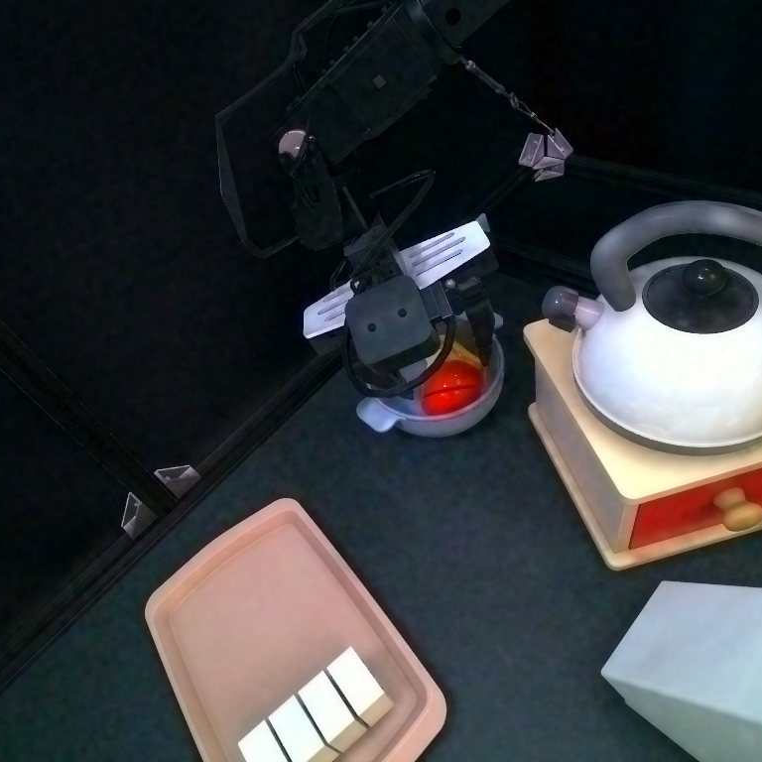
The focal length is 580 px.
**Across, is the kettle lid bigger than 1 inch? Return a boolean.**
true

